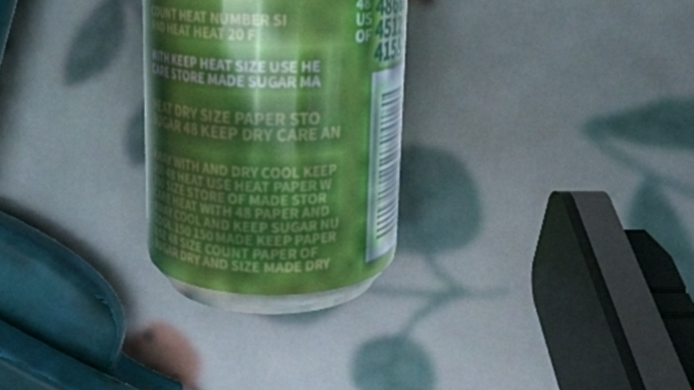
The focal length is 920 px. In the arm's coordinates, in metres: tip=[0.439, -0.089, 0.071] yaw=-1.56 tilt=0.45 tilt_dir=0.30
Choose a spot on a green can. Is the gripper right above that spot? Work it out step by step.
Green can: at (277, 175)
Spot straight below the gripper: (283, 139)
Error right in the picture ≈ -0.001 m
Error up in the picture ≈ -0.008 m
Picture right, in the arm's axes = (cos(yaw), sin(yaw)) = (cos(-1.56), sin(-1.56)) = (0.011, -1.000)
Picture up, in the arm's axes = (-sin(yaw), cos(yaw)) = (1.000, 0.011)
Move = error right × picture right + error up × picture up = -0.001 × (0.011, -1.000) + (-0.008) × (1.000, 0.011) = (-0.008, 0.001) m
New position = tip + move = (0.439, -0.089) + (-0.008, 0.001) = (0.431, -0.088) m
Length of the move = √((-0.008)² + 0.001²) = 0.008 m
Lined up (within 0.02 m)? 0.008 < 0.02, so yes
